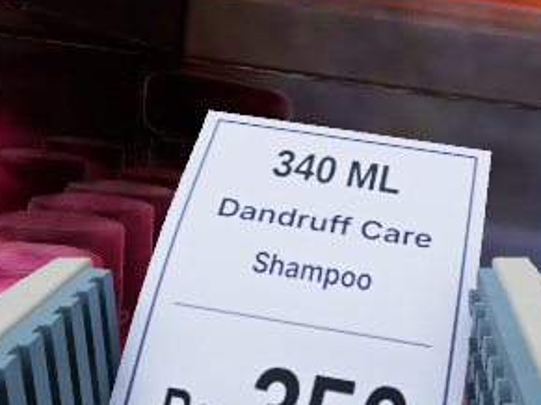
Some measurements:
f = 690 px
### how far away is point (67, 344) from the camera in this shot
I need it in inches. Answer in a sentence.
Relative to the camera, point (67, 344) sits at a depth of 3 in.

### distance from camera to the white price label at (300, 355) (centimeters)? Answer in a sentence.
The range from the camera to the white price label at (300, 355) is 8 cm.

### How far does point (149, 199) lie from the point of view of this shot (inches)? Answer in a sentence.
In this image, the depth of point (149, 199) is roughly 14 in.

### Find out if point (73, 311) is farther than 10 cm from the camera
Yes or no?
no

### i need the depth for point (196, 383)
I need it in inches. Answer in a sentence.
The camera is separated from point (196, 383) by 3 in.

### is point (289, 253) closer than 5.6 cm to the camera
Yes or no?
no

